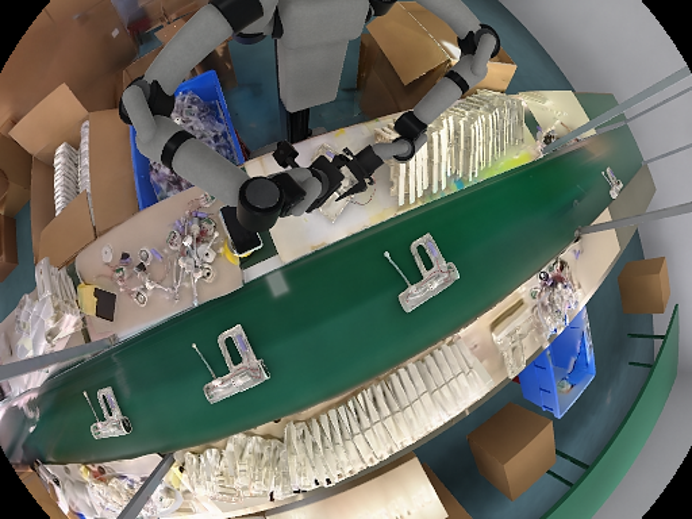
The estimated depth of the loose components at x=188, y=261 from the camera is 0.662 meters.
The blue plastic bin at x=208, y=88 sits 0.894 meters from the camera.
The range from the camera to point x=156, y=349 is 0.683 meters.
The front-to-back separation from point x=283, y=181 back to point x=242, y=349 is 0.323 meters.
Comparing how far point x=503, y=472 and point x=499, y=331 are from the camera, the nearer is point x=499, y=331.
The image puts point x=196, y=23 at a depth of 0.260 meters.
